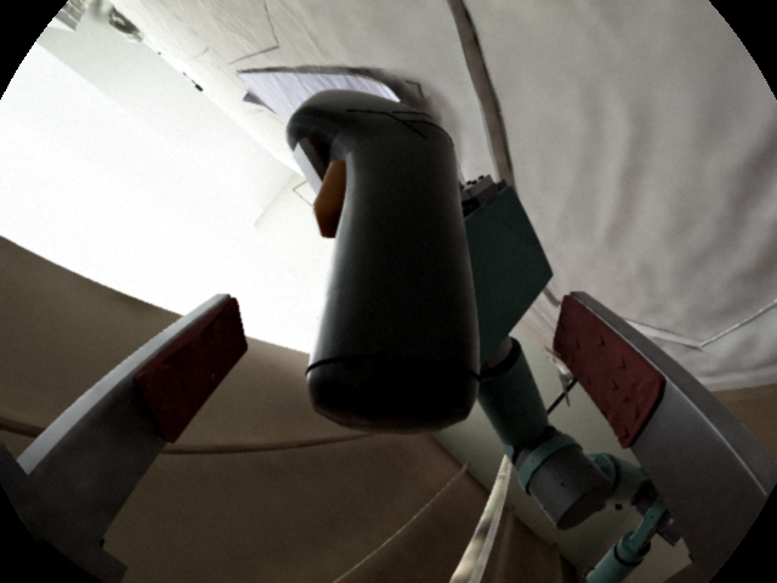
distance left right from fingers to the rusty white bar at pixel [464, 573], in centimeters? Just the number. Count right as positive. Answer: 6.4
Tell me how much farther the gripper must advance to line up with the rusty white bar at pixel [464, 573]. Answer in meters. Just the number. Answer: 0.010
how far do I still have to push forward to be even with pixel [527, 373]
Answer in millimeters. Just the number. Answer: 91
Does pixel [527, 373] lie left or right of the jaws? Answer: right
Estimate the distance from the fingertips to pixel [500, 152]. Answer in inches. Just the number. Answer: 10.8
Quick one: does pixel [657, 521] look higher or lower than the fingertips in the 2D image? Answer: lower
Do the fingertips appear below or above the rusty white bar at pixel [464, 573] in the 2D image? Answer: above
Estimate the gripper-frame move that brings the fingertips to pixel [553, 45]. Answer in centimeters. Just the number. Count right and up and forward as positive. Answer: 9.4, 13.4, 10.2
